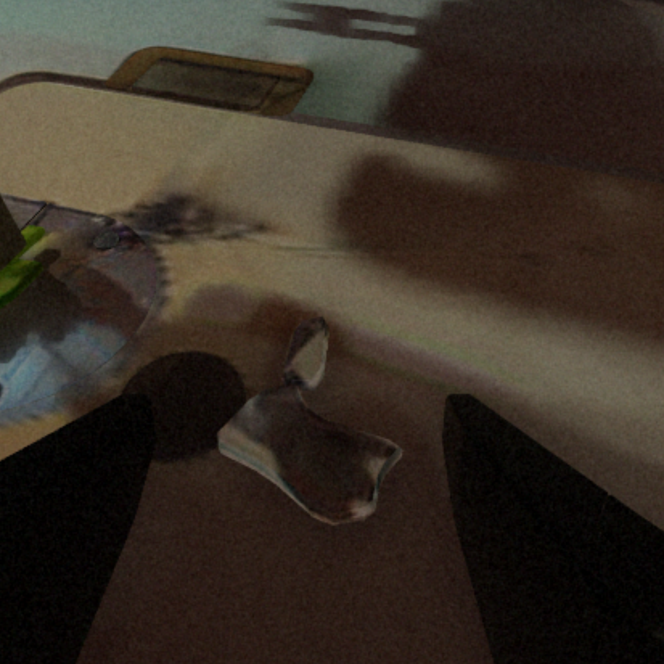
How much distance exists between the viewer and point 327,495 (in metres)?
0.096

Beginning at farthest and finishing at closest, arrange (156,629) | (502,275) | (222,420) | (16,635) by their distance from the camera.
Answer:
1. (502,275)
2. (222,420)
3. (156,629)
4. (16,635)

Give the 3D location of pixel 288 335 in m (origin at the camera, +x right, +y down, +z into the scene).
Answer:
(-0.009, 0.001, 0.125)

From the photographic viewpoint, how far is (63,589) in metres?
0.074

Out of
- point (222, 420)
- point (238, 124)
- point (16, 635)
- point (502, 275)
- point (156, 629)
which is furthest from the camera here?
point (238, 124)

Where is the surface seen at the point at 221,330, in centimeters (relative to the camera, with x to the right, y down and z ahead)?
(-2.4, 0.0, 12.6)

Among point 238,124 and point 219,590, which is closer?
point 219,590

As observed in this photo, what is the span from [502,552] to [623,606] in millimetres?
24

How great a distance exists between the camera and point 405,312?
0.129 m

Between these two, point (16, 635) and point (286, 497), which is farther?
point (286, 497)

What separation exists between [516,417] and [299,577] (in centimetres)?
5.1

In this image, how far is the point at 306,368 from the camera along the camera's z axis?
112 mm

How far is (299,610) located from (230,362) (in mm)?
51

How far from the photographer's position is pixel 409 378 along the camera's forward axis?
0.117 meters

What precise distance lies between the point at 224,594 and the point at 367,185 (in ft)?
0.360

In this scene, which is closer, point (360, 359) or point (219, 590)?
point (219, 590)

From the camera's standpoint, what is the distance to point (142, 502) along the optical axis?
0.101 m

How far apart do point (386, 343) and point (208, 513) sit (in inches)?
1.98

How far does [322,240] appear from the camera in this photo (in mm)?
144

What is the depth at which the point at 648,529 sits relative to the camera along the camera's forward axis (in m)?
0.058

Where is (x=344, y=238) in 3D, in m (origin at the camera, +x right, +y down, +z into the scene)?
(0.003, -0.024, 0.144)

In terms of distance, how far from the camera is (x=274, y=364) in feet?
0.394

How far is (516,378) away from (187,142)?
119mm
